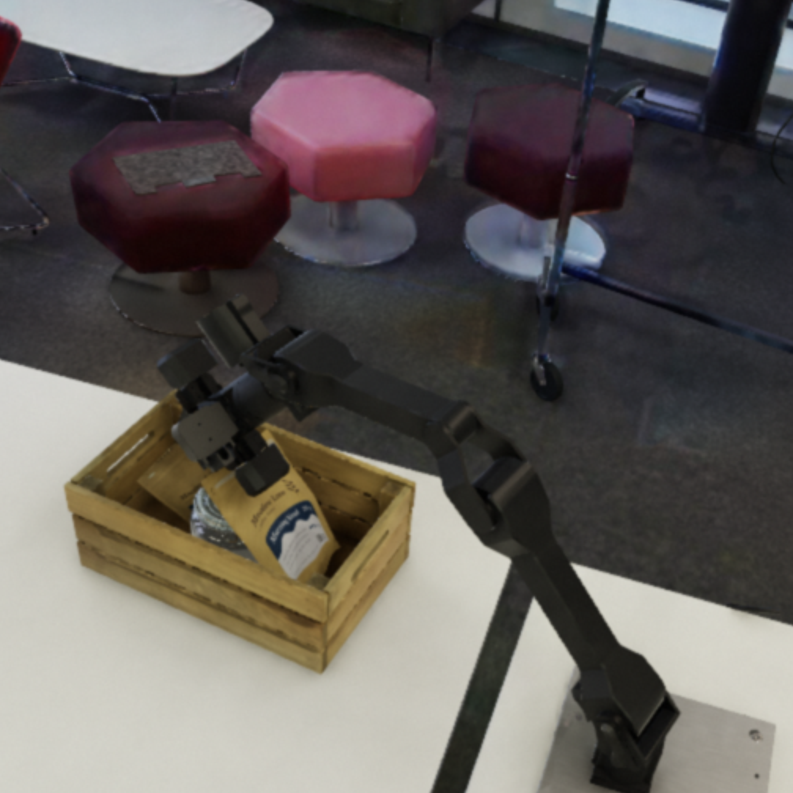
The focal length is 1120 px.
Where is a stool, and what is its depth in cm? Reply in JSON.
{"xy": [167, 261], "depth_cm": 275.5}
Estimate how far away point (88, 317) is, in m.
2.962
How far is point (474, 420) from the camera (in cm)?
109.9
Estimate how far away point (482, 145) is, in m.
3.090
